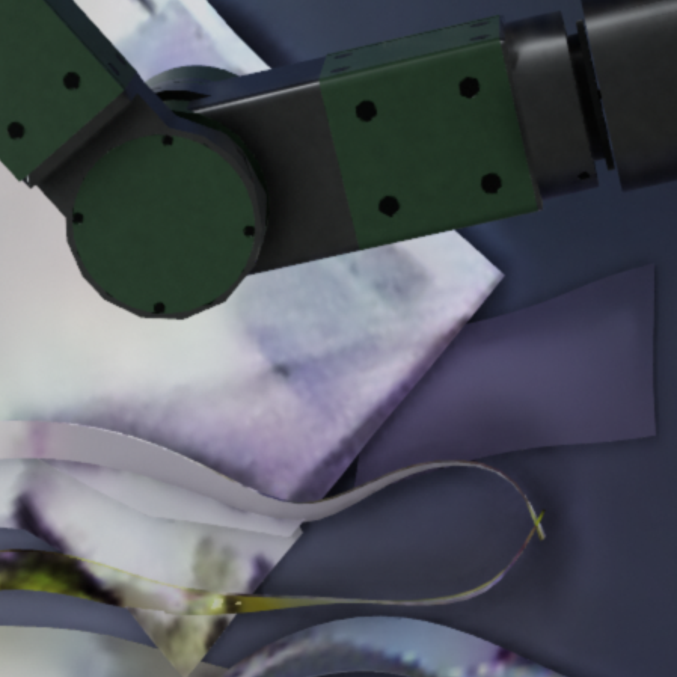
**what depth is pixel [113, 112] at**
approx. 904 millimetres

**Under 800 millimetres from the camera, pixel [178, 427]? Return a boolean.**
false

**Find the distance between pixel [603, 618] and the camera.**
approx. 1161 millimetres

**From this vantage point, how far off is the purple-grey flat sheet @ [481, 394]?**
approx. 1166 millimetres

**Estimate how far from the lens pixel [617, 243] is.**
approx. 1168 millimetres

